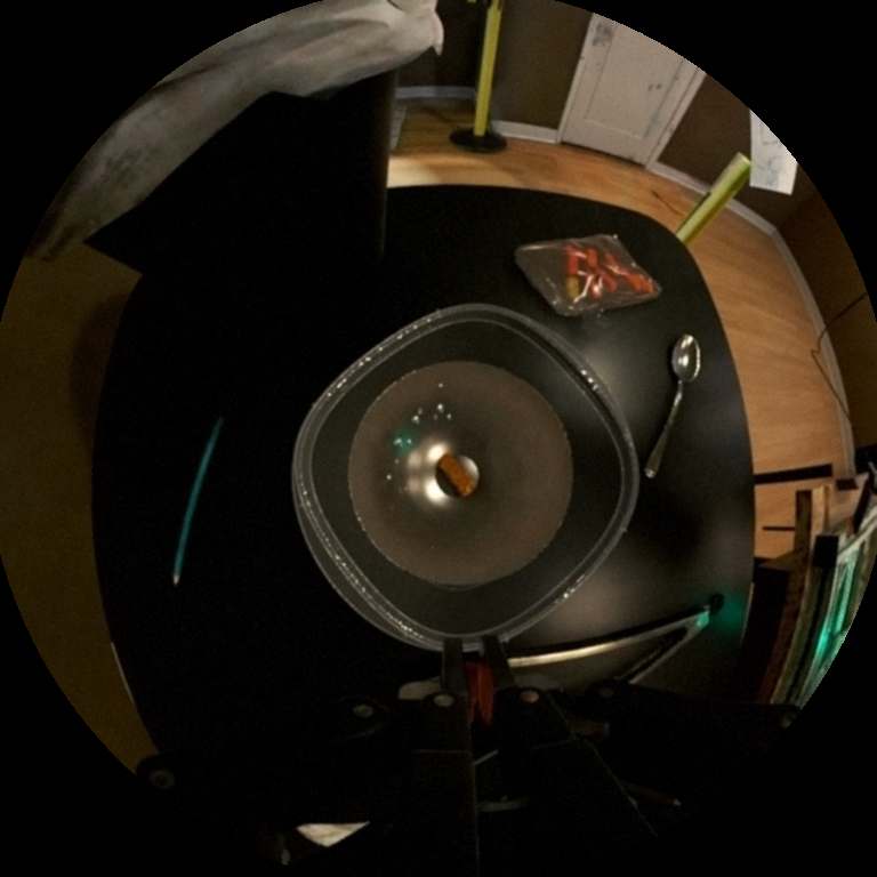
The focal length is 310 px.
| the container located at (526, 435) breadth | 128 mm |
